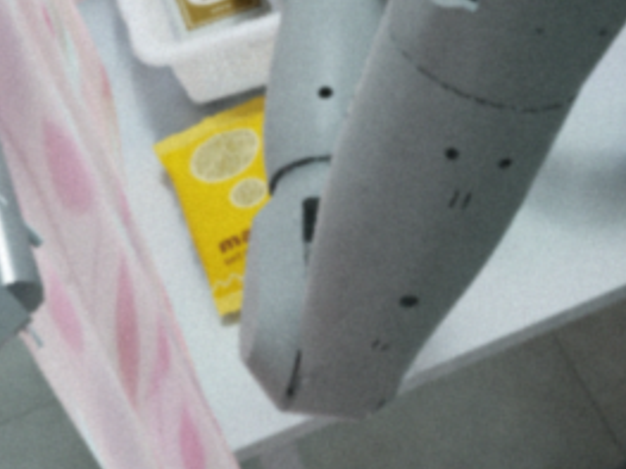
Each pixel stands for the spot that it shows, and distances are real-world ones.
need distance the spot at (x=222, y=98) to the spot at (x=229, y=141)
Best guess: 0.1 meters.

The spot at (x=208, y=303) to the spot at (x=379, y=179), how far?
roughly 0.5 meters

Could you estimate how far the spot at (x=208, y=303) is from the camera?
Roughly 1.3 meters from the viewpoint.

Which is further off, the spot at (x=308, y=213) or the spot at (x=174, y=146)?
Looks like the spot at (x=174, y=146).

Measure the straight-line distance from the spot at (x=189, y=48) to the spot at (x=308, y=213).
Just about 0.4 meters.

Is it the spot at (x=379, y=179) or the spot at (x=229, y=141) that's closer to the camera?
Pretty sure it's the spot at (x=379, y=179).

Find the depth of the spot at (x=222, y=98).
Roughly 1.4 meters.

